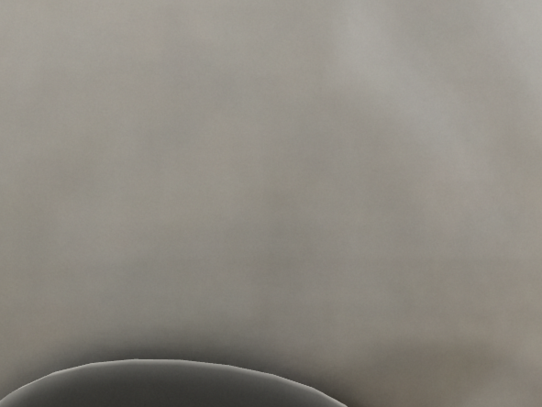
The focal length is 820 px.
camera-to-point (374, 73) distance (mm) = 79
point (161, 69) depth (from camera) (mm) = 79
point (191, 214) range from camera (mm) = 84
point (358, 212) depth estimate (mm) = 84
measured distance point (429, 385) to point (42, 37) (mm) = 55
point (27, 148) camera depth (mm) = 81
